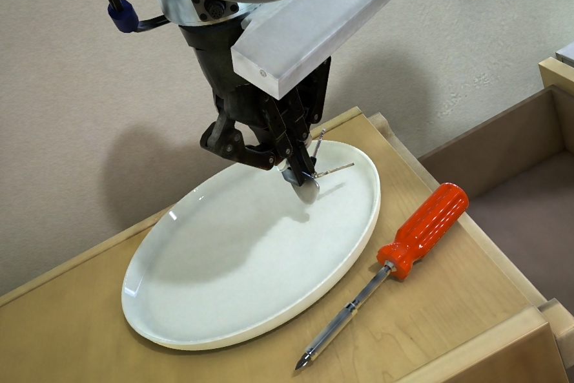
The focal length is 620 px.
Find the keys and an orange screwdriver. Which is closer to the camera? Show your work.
Keys: at (305, 190), depth ≈ 53.8 cm
Orange screwdriver: at (409, 245), depth ≈ 46.1 cm
Depths: 46.1 < 53.8
Closer: orange screwdriver
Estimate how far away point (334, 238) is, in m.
0.534
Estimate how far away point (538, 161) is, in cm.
78.2
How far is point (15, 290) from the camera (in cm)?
70.3
